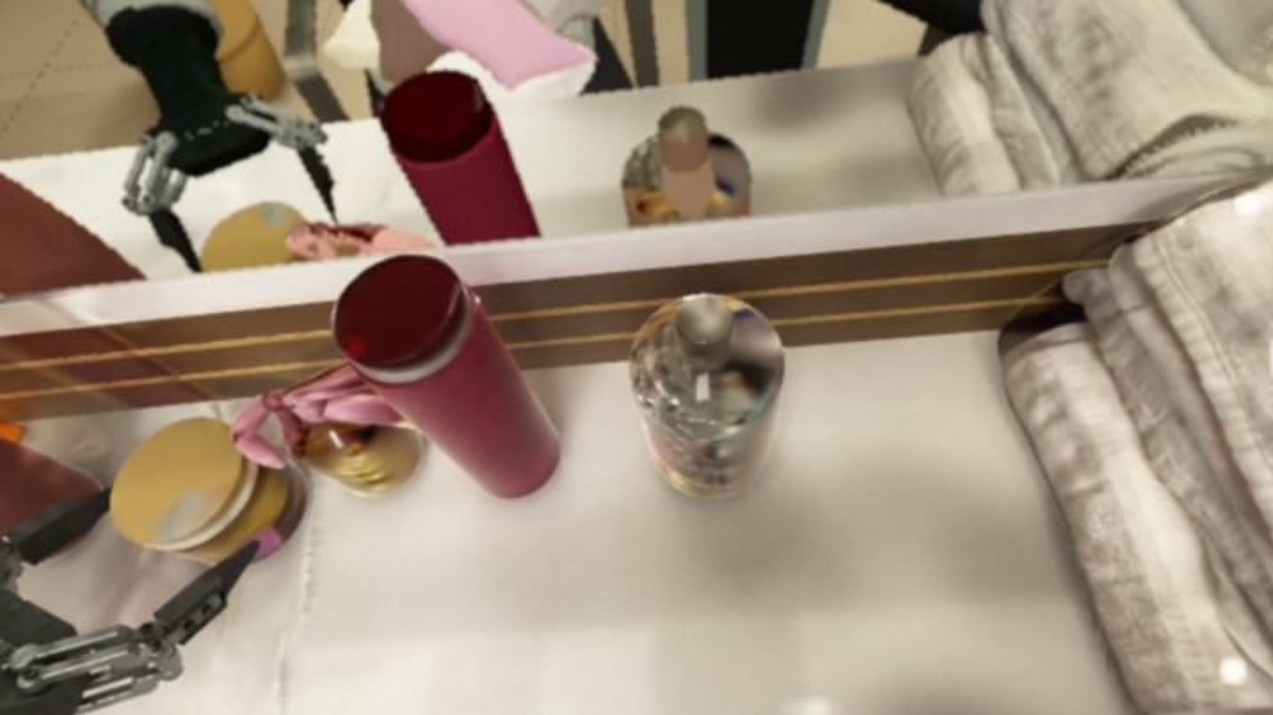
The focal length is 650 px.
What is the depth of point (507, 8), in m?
0.234
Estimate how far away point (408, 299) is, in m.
0.280
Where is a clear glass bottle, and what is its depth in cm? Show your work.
Position in the image: (722, 433)
Endpoints: (635, 396), (780, 396)
Apparent size = 780 − 635 = 145 px
Actual size ≈ 7.3 cm
Distance from the camera = focal length × actual size / apparent size = 650 × 7.3 / 145 = 32.7 cm
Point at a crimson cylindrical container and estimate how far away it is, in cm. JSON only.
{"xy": [516, 449], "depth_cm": 36.9}
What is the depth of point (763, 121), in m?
0.286
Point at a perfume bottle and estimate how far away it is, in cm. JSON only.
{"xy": [329, 409], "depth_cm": 36.9}
